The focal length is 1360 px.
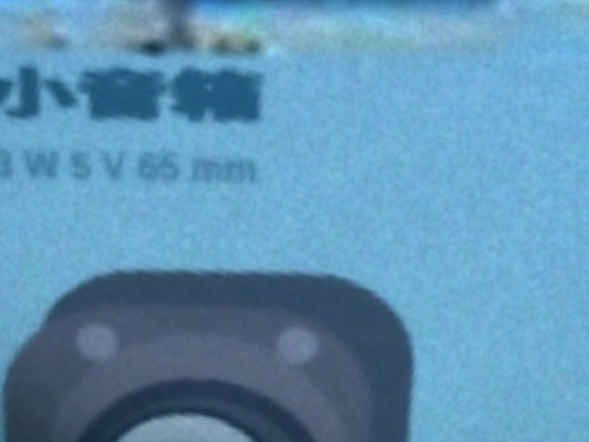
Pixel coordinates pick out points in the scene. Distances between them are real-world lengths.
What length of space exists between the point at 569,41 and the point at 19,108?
0.042 m

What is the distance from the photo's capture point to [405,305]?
4.46 inches

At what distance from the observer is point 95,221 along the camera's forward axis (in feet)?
0.359

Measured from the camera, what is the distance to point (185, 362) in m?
0.116

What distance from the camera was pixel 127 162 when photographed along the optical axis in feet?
0.352

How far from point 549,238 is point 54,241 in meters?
0.040

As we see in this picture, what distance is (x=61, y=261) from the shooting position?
11.1cm

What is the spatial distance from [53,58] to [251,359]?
0.102 ft

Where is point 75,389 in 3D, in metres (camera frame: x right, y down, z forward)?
(-0.019, 0.015, 0.117)

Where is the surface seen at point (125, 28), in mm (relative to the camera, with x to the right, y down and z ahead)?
(-13, -15, 102)

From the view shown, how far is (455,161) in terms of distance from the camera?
10.7 cm

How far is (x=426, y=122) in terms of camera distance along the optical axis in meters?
0.106

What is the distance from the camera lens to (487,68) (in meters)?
0.104

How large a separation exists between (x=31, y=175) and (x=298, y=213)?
22 mm
